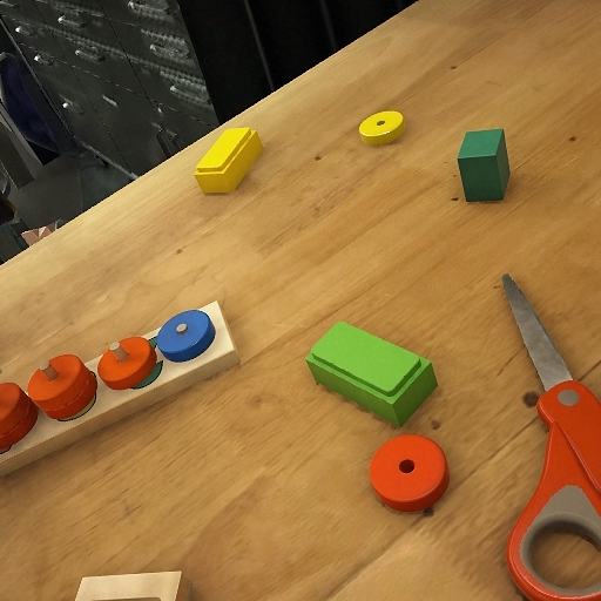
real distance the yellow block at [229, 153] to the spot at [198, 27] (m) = 0.25
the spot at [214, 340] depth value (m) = 0.43
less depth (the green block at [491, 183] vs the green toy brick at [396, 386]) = green toy brick
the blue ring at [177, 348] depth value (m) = 0.42
